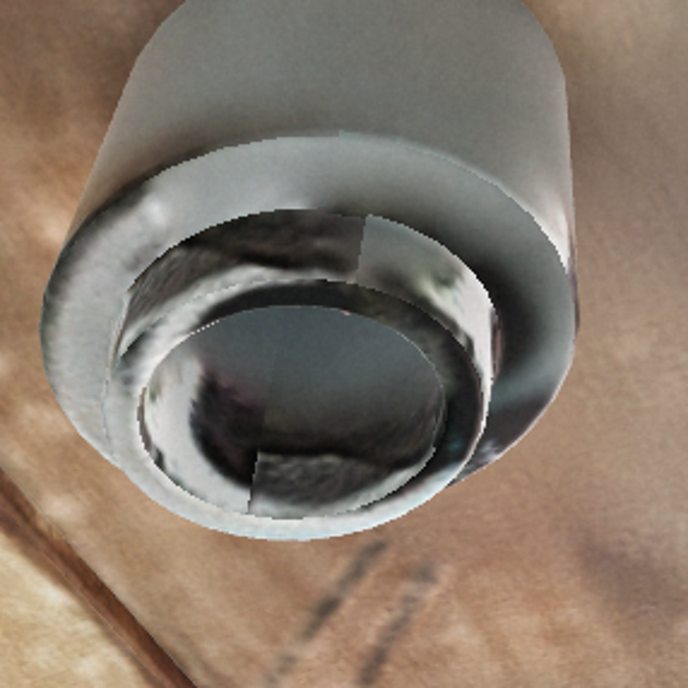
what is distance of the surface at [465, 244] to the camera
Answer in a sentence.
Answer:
The surface at [465, 244] lies at roughly 174 mm from the camera.
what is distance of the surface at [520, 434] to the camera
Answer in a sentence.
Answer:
The surface at [520, 434] lies at roughly 195 mm from the camera.
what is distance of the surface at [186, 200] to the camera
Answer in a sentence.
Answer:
The surface at [186, 200] lies at roughly 174 mm from the camera.
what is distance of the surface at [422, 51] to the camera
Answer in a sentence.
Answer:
The surface at [422, 51] lies at roughly 185 mm from the camera.
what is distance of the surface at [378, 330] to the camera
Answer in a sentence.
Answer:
The surface at [378, 330] lies at roughly 215 mm from the camera.
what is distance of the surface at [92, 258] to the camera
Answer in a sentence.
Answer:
The surface at [92, 258] lies at roughly 181 mm from the camera.
